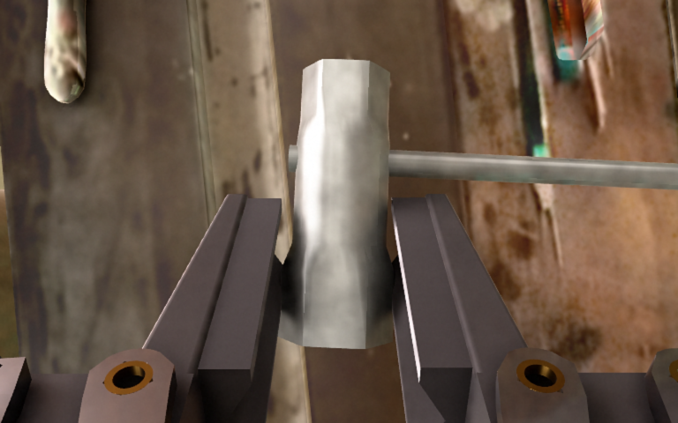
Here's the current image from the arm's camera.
### Is the gripper more to the left than the paint brush is?
A) Yes
B) No
B)

### From the camera's perspective on the wrist, up or down to point at the paint brush?
A) up
B) down
A)

### How far is the paint brush in front of your fingers, counting only the gripper's forward direction?
A) 3.9 centimetres
B) 8.0 centimetres
B)

